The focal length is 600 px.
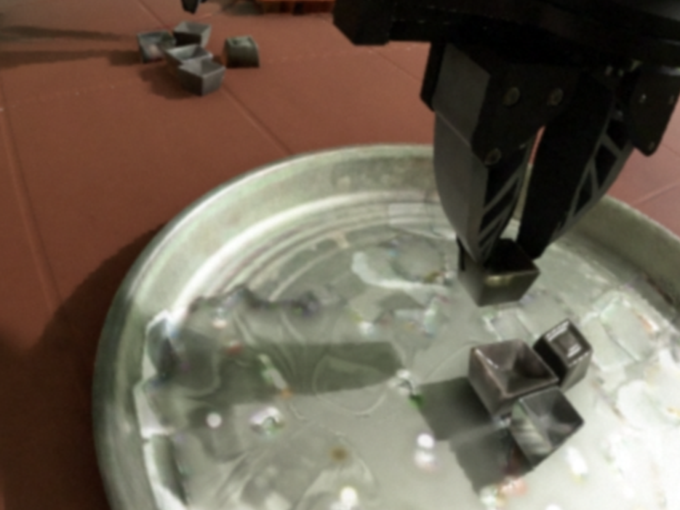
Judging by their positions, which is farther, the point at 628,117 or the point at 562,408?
the point at 562,408

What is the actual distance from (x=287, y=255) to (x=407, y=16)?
5.91 inches

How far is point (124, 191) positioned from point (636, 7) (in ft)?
0.80

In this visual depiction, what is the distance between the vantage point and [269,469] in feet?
0.61

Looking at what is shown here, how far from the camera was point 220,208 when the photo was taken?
255 mm

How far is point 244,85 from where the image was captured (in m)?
0.39

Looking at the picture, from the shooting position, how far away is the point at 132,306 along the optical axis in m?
0.20

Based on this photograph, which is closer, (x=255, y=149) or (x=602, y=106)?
(x=602, y=106)

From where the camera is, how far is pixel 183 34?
417mm

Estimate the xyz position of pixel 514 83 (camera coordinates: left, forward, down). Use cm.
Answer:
(-4.3, 14.0, -4.2)

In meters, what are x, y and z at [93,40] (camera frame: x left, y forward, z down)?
(0.197, 0.425, -0.166)

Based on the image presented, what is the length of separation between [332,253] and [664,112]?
15.6cm

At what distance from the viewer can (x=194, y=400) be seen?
0.657 feet

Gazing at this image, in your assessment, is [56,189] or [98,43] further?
[98,43]

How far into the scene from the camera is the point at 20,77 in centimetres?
36.4

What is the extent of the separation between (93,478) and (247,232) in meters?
0.13

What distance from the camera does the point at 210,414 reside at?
7.75 inches
